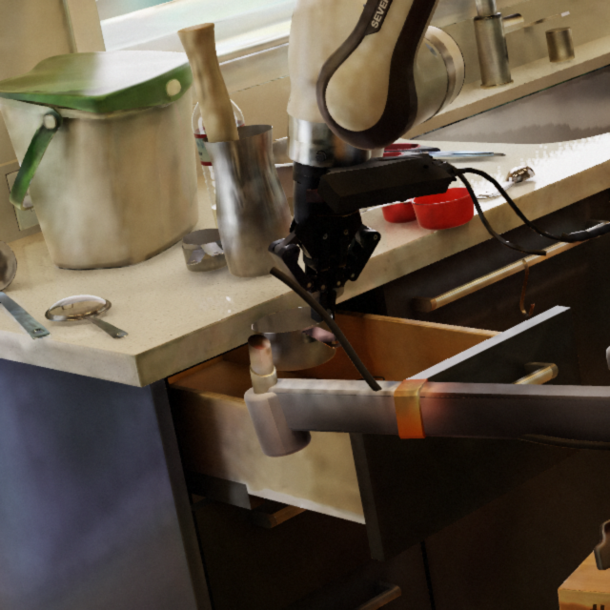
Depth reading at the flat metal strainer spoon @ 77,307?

Somewhere near 2.03 metres.

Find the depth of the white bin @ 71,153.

Roughly 2.19 metres from the viewpoint.

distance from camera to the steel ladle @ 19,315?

Its depth is about 2.10 metres.

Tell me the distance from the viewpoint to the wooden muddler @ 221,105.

Roughly 2.05 metres from the viewpoint.

